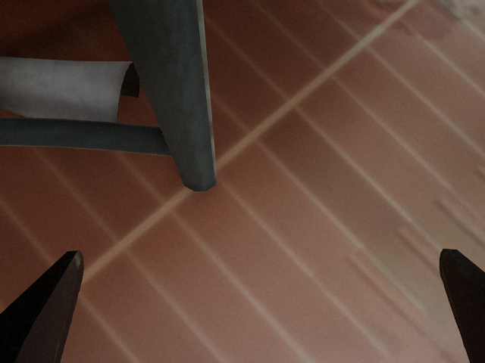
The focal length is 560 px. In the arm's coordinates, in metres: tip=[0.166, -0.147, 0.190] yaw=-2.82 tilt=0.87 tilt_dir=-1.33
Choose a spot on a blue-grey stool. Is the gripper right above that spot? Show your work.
Blue-grey stool: pixel (177, 32)
Going straight down, the gripper lands at: (218, 316)
Offset right in the image: about -0.026 m
Offset up in the image: about 0.102 m
Image right, in the arm's axes = (cos(yaw), sin(yaw)) = (cos(-2.82), sin(-2.82)) = (-0.949, -0.316)
Image up, in the arm's axes = (-sin(yaw), cos(yaw)) = (0.316, -0.949)
Move = offset right * image right + offset up * image up = -0.026 * (-0.949, -0.316) + 0.102 * (0.316, -0.949) = (0.057, -0.089) m
Target = tip + move = (0.166, -0.147) + (0.057, -0.089) = (0.223, -0.236) m
Length of the move = sqrt(0.057^2 + (-0.089)^2) = 0.106 m
Lined up (within 0.02 m)? 0.106 >= 0.02, so no
